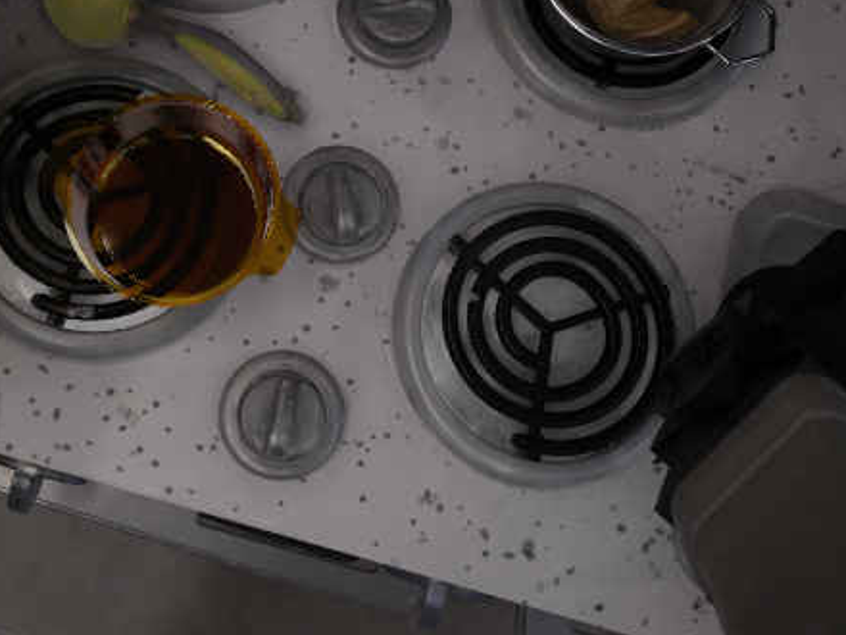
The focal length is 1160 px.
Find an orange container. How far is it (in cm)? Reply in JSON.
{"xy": [141, 183], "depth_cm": 49.7}
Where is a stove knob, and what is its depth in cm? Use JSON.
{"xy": [348, 195], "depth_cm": 50.1}
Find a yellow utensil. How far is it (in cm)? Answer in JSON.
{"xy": [81, 18], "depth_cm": 53.3}
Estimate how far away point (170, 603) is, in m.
1.040
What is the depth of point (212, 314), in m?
0.506
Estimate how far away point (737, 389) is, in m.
0.322
